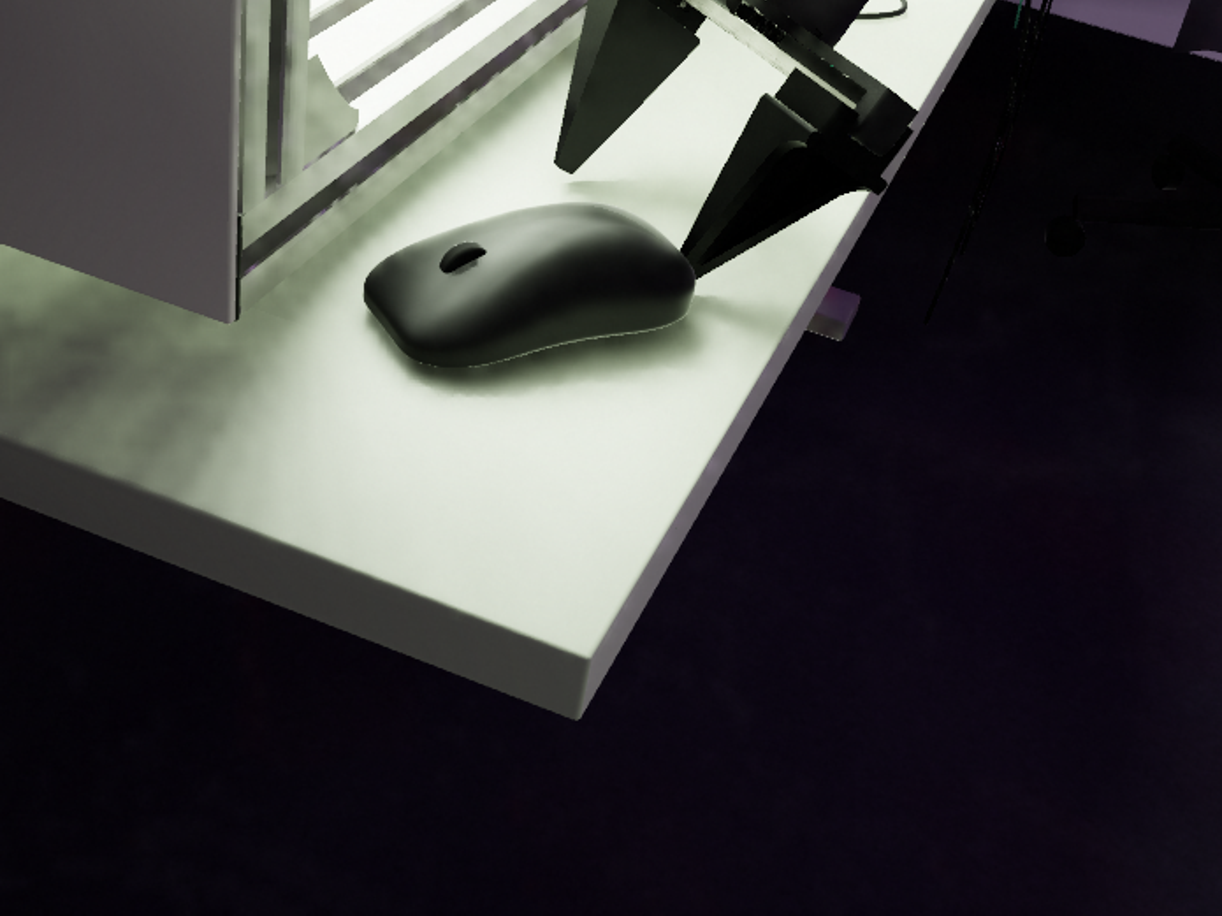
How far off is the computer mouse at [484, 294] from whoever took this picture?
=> 54.6 cm
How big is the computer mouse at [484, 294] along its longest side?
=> 11.2 cm
